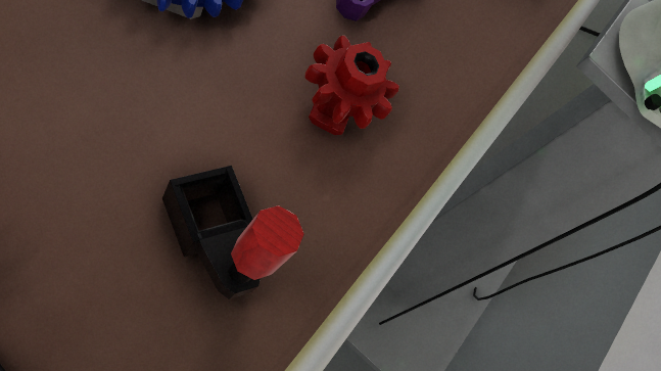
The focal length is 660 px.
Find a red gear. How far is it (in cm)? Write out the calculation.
Pixel: (365, 74)
Edges: (314, 95), (388, 69)
Apparent size = sqrt((388 - 314)^2 + (95 - 69)^2) = 78 px
Real size: about 4.4 cm
Distance = focal length * real size / apparent size = 660 * 4.4 / 78 = 37.2 cm
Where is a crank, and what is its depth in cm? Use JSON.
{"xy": [227, 260], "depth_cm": 33.9}
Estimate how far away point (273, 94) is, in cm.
40.9
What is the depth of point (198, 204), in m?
0.371
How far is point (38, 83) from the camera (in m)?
0.362
